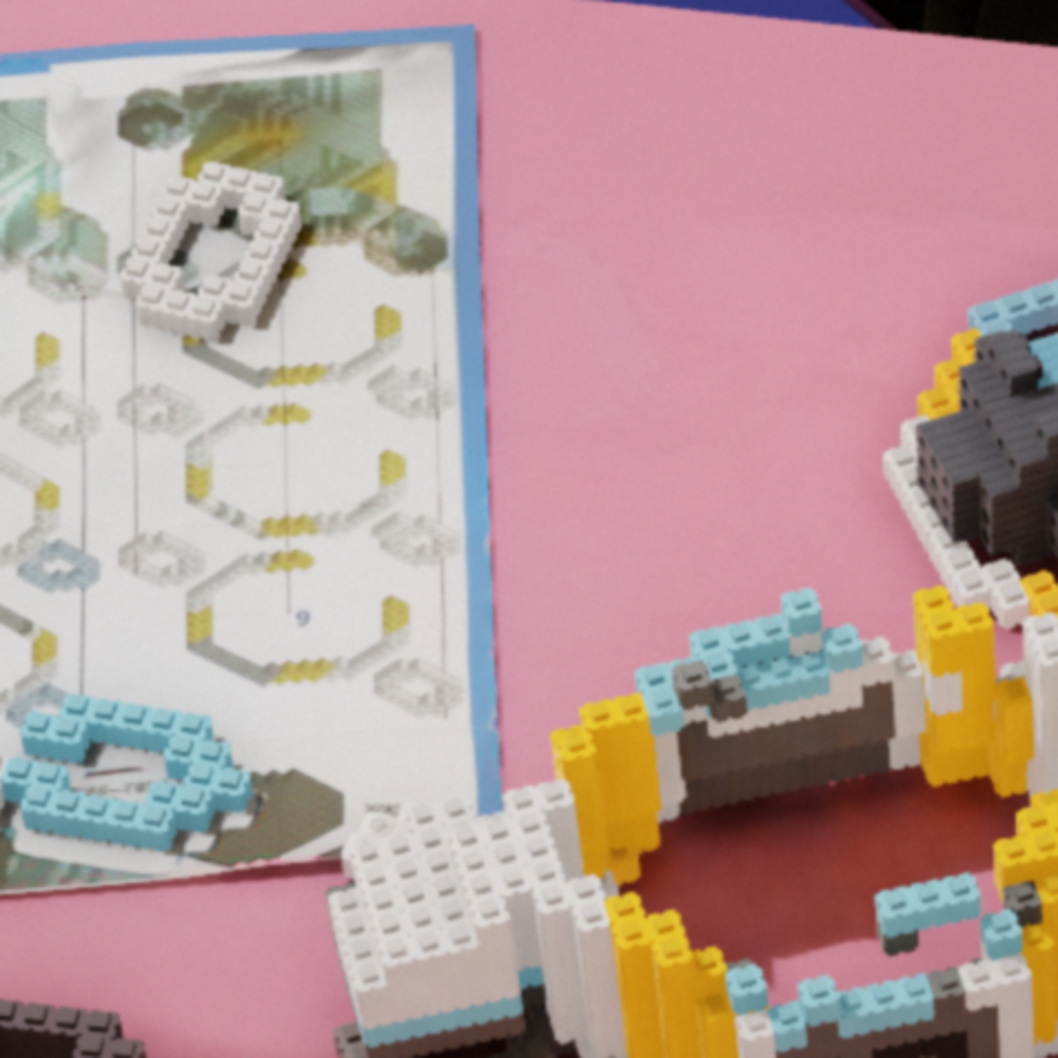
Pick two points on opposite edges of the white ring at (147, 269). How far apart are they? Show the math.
True span ~ 2.9 cm
Edges: (146, 220), (274, 282)
Apparent span = sqrt((274 - 146)**2 + (282 - 220)**2) = 142 px
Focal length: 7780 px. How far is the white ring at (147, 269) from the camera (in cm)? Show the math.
Distance = focal length * true span / apparent span = 7780 * 2.9 / 142 = 158.9 cm
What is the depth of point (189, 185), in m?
1.550
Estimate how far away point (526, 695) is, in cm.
146.7
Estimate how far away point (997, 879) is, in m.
1.384
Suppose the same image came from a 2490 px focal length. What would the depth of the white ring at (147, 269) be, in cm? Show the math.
Distance = focal length * true span / apparent span = 2490 * 2.9 / 142 = 50.9 cm
